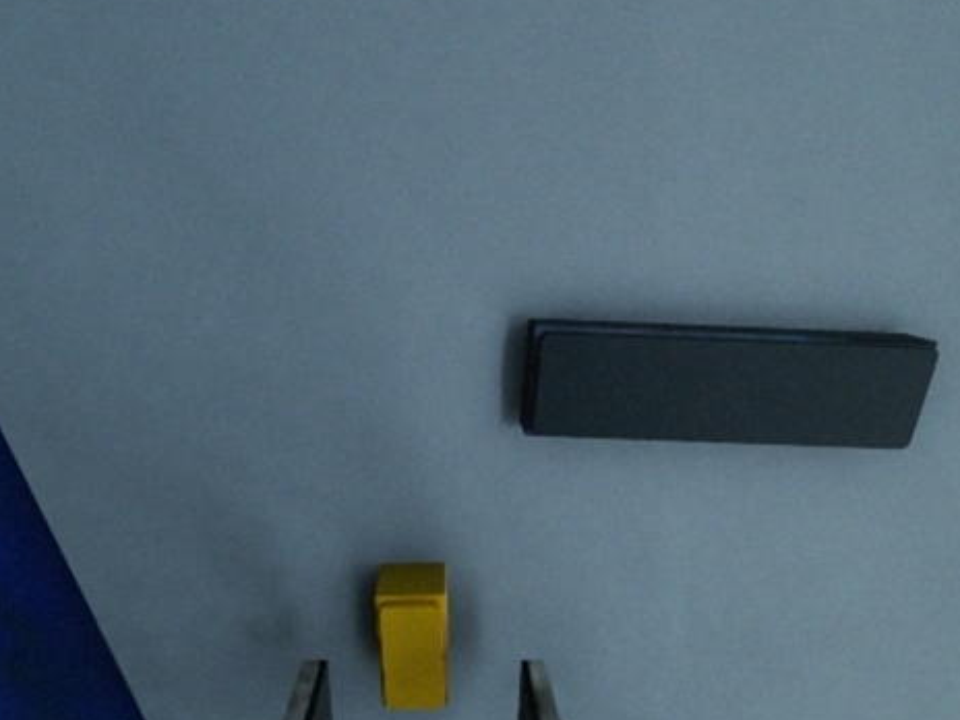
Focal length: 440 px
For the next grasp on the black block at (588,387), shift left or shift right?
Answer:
right
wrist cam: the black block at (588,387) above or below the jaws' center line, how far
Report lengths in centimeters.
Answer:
up by 6.6
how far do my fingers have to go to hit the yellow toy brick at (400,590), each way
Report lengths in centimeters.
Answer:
left by 0.6, then up by 1.8, then forward by 1.0
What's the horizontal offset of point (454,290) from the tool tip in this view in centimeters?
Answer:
right by 0.6
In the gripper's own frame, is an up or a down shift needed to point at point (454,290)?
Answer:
up
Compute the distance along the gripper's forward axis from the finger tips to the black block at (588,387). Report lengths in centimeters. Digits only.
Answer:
1.0
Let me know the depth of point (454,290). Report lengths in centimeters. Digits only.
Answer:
9.0
